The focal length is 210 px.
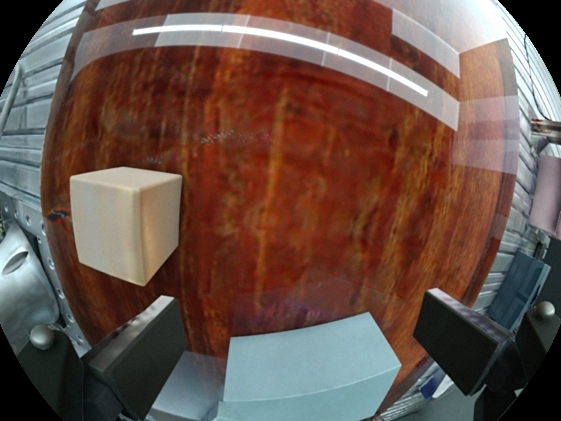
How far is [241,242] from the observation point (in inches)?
6.09

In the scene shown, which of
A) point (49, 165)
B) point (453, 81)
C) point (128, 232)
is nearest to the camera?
point (128, 232)

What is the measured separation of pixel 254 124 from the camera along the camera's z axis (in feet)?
0.437

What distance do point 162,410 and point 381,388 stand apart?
45.6 cm

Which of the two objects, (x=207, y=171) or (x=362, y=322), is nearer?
(x=207, y=171)

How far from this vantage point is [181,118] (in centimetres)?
12.7

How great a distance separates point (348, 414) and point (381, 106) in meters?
0.300

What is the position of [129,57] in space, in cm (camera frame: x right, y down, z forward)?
(-12.4, -12.6, 10.6)

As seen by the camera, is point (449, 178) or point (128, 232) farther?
point (449, 178)

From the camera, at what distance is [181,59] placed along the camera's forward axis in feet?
0.374

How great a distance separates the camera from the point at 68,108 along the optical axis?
104 millimetres

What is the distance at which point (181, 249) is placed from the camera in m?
0.153

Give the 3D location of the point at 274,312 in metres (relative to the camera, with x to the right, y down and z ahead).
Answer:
(-0.005, 0.093, 0.175)

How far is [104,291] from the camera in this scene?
15.3cm

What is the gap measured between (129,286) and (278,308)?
5.81 inches

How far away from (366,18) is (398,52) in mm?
40

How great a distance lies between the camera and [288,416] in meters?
0.125
